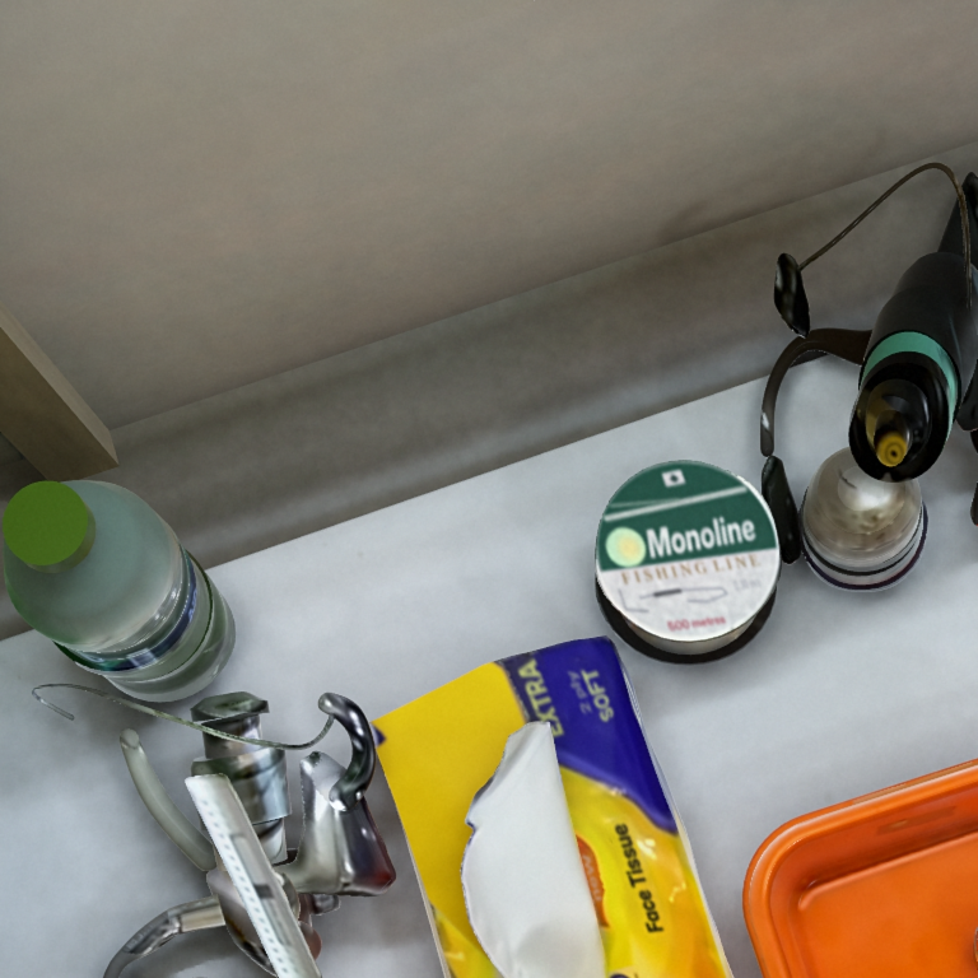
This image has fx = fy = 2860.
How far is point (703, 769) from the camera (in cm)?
120.3
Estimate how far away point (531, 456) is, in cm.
124.4
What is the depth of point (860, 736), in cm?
120.1
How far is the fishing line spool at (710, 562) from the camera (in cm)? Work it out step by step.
Actual size ≈ 7.5 cm
Endpoints: (595, 562), (781, 562)
Size in the image = 781 - 595 = 186 px
Depth = focal length · actual size / size in the image = 2860 · 7.5 / 186 = 115.3 cm
